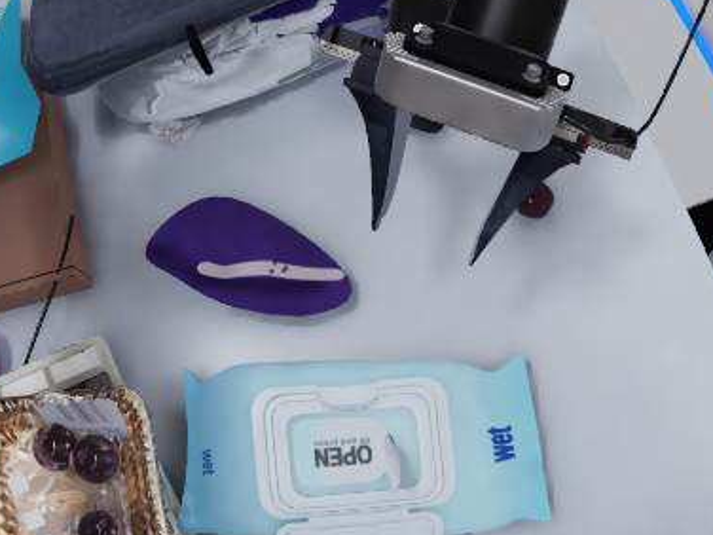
Give the depth of the sky blue wet wipes packet seen at x=285, y=463 relative to the camera. Don't use digits.
forty-one centimetres

In this picture, how far from the camera is the spot at x=300, y=370? Don't use digits.
forty-three centimetres

Which is farther away in this picture, the spot at x=255, y=255 or the spot at x=482, y=57?
the spot at x=255, y=255

Which object has the greater depth, the spot at x=499, y=16 or the spot at x=82, y=285?
the spot at x=82, y=285

From the camera, how far is the spot at x=245, y=18? Don't use digits.
fifty centimetres

Distance between the spot at x=245, y=18 and the sky blue wet wipes packet seen at x=285, y=463 please
Don't use digits.
thirty-one centimetres

depth of the spot at x=277, y=54
Don't use digits.
fifty-two centimetres

